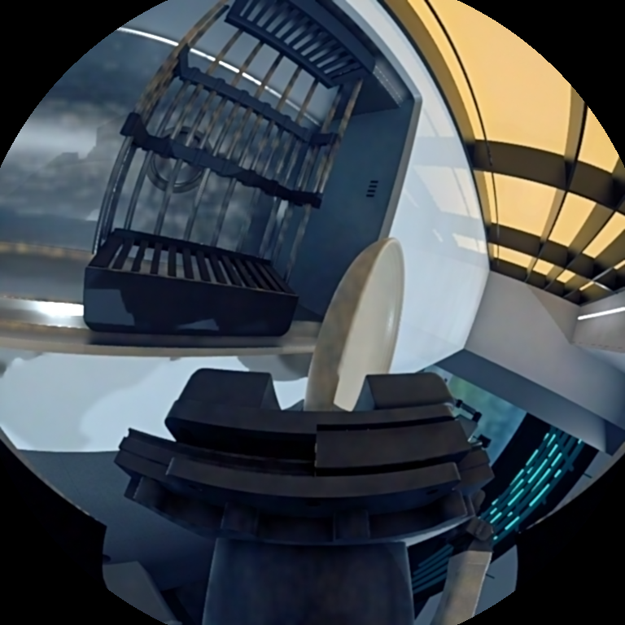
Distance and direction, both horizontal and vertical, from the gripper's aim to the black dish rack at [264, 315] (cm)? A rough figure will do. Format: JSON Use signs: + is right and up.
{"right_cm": -5, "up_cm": 1}
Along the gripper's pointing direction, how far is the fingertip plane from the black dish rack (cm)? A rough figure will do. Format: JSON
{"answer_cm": 10}
